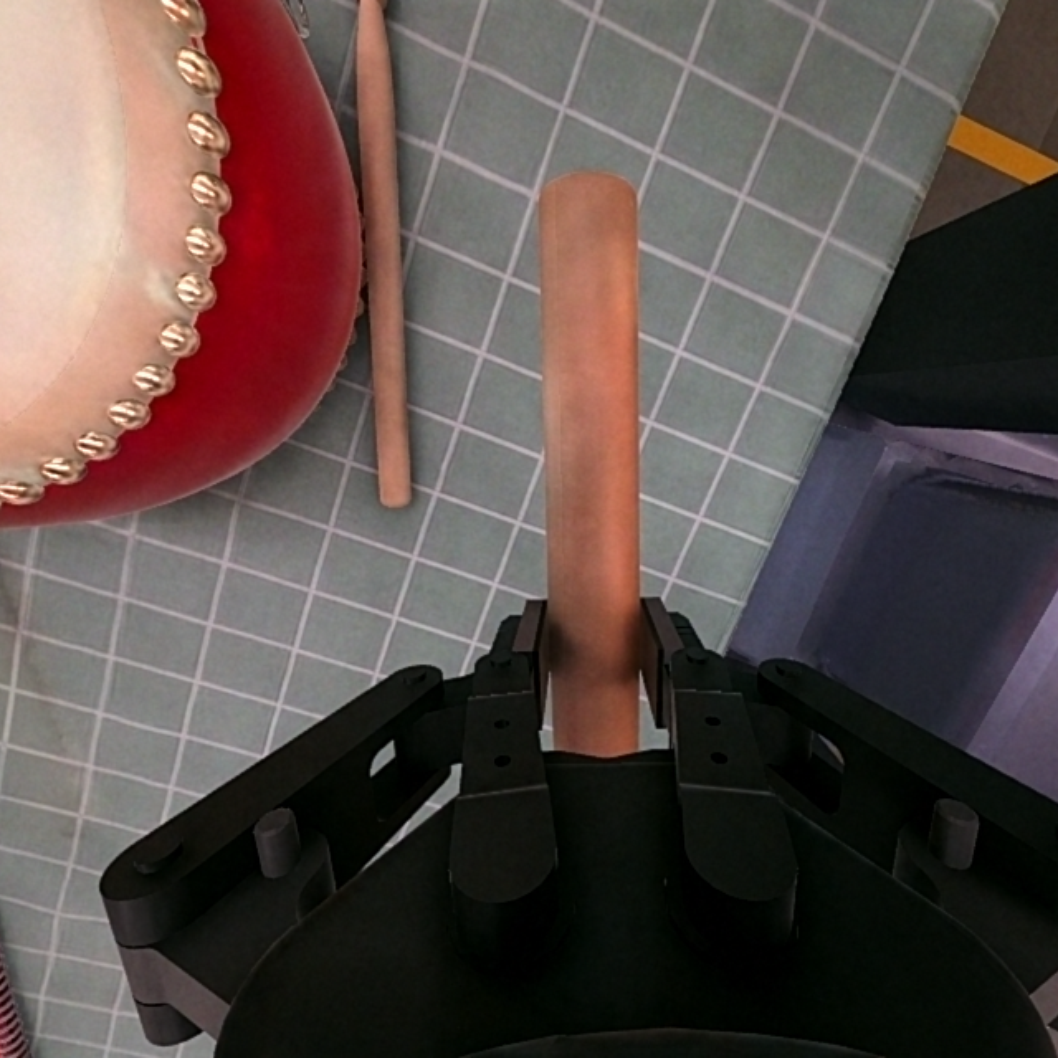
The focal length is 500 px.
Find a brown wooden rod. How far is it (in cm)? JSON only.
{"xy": [604, 414], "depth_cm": 12.4}
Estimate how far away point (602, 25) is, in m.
0.230
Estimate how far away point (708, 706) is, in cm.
8.6
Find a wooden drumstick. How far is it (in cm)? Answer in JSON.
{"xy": [379, 207], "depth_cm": 22.9}
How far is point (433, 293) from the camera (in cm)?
25.2
